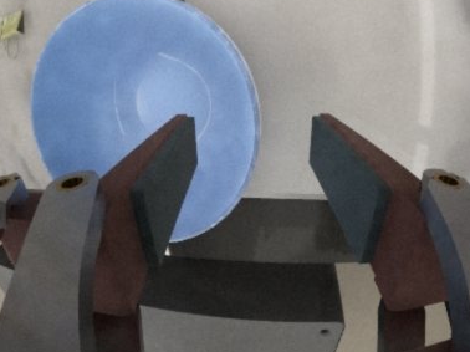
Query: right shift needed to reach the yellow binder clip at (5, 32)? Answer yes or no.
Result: no
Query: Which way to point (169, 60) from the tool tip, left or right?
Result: left
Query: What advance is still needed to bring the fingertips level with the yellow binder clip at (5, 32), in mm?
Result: 120
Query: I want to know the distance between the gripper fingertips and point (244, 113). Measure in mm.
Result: 72
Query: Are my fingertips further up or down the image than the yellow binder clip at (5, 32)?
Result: down
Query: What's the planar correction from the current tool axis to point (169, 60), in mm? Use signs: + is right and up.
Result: [-57, 28]
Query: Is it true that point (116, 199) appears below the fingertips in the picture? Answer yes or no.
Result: yes
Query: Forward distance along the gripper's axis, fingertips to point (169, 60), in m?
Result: 0.102
